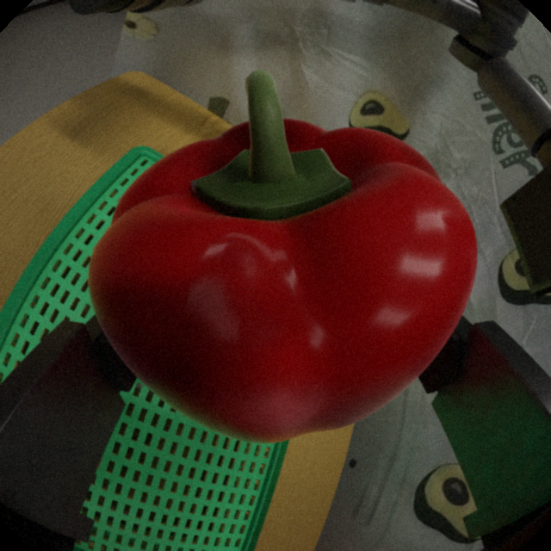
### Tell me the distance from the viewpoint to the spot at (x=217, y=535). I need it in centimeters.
about 9.0 centimeters

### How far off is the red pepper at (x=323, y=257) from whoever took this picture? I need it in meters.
about 0.023 meters

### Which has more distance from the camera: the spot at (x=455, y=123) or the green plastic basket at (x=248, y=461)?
the spot at (x=455, y=123)

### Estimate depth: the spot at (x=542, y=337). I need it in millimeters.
about 154 millimeters

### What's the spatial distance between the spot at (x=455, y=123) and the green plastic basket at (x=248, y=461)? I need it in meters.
about 0.434 meters

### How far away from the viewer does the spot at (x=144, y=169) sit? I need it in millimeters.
about 149 millimeters

